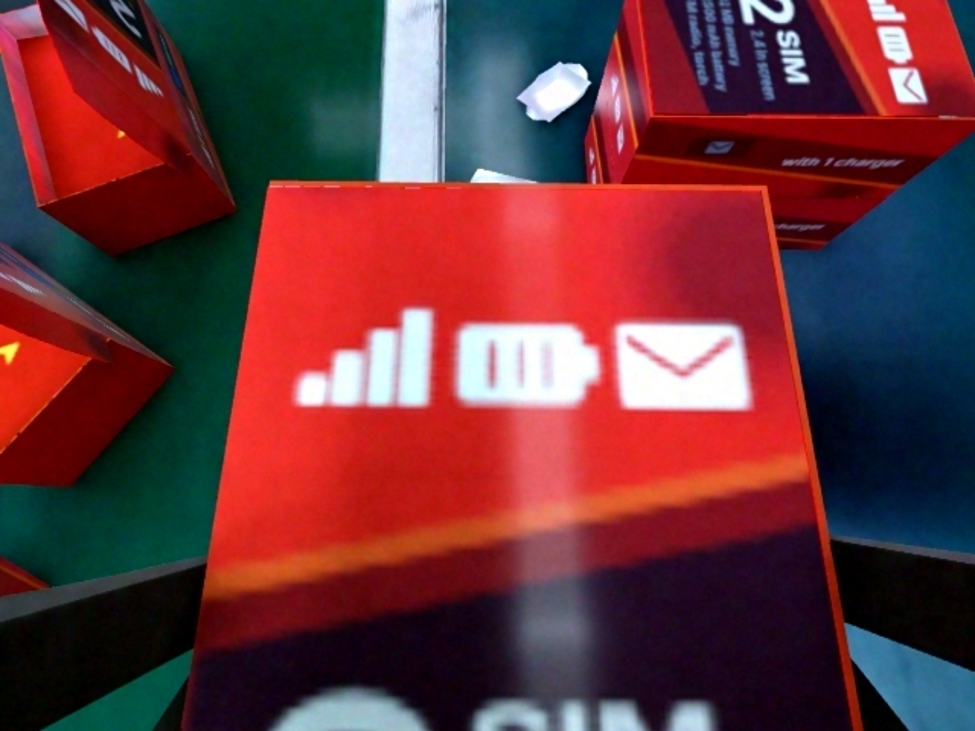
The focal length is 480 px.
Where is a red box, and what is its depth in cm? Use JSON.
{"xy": [93, 69], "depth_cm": 20.3}
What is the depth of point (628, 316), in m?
0.07
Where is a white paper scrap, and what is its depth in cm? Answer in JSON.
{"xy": [562, 87], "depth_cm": 32.7}
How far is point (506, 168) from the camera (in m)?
0.31
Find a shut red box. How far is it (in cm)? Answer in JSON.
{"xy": [806, 229], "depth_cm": 27.6}
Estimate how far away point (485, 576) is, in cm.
6.1
